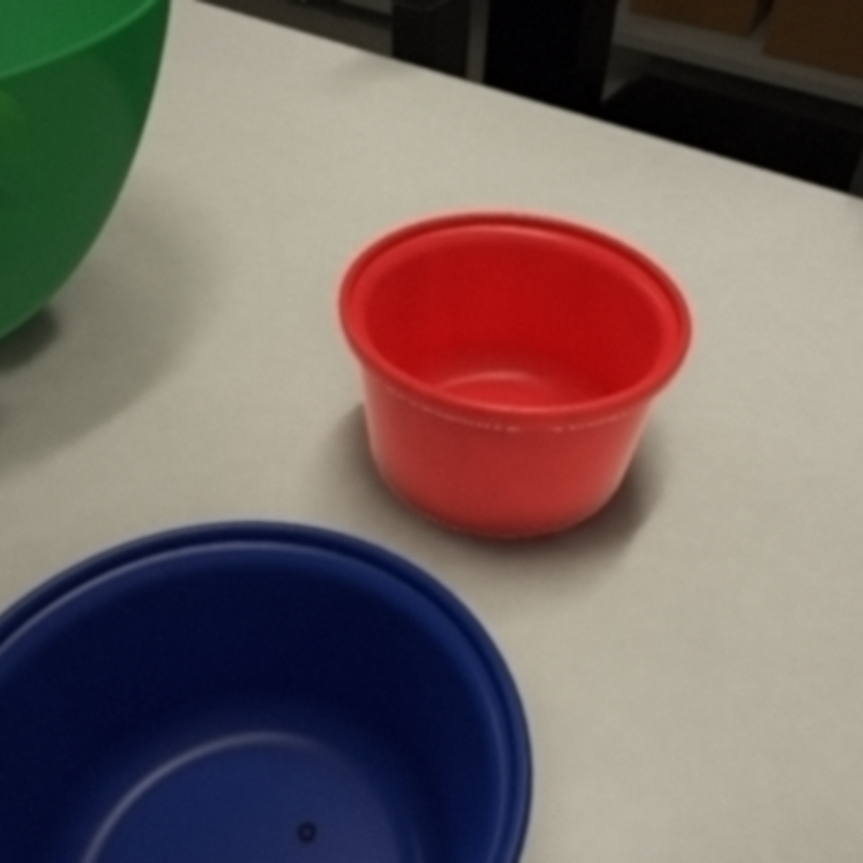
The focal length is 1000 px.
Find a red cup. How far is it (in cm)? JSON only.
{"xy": [532, 354], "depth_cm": 24.0}
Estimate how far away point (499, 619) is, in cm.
18.9
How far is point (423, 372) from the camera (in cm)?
23.6
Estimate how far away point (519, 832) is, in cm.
11.6
